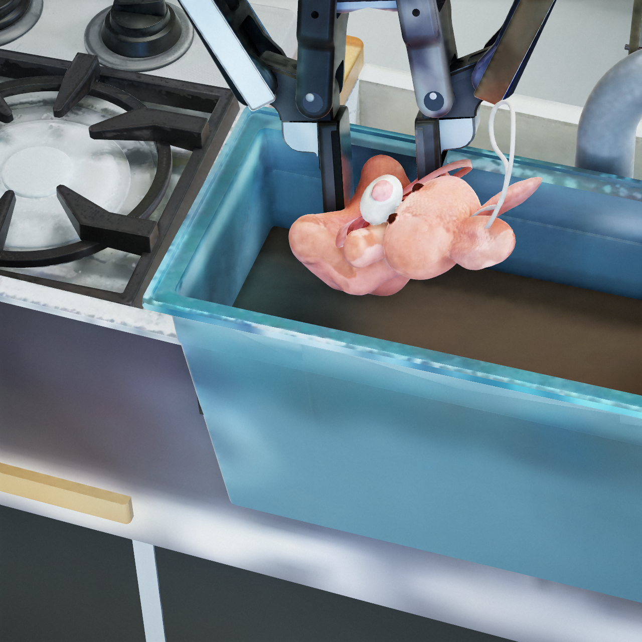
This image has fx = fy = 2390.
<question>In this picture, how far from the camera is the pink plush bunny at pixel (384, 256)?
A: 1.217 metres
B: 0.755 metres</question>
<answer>B</answer>
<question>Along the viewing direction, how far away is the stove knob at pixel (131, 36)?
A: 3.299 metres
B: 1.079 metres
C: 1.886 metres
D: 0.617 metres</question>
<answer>B</answer>
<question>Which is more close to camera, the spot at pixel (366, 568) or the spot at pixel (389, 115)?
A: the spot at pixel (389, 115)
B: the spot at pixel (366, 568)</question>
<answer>B</answer>
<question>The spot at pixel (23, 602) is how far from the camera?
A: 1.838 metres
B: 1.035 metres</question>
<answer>B</answer>
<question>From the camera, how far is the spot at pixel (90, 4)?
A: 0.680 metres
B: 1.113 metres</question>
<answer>B</answer>
